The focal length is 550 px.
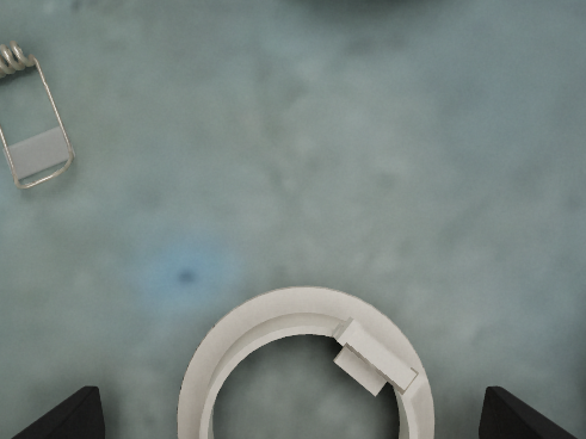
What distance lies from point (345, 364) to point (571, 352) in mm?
61

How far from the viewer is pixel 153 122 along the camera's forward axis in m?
0.142

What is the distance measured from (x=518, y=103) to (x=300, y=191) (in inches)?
2.44

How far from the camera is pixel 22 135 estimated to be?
0.465ft

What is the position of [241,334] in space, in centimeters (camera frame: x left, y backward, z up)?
(1.3, -13.5, -2.8)

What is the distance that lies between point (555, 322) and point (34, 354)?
0.425ft

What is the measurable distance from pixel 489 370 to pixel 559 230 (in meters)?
0.039

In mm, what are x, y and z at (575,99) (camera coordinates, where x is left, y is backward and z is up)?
(-74, -145, 32)

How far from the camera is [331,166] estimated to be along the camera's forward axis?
0.142 meters

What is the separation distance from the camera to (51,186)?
0.461ft

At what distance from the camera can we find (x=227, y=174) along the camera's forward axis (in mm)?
141

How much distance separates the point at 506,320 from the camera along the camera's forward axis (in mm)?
139

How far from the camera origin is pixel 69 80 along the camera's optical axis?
0.470 ft

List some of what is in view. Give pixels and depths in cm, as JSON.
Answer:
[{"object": "metal spring clip", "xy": [29, 164], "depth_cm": 13.8}, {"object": "white round plastic housing", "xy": [378, 352], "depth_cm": 11.2}]

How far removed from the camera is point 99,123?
0.142m
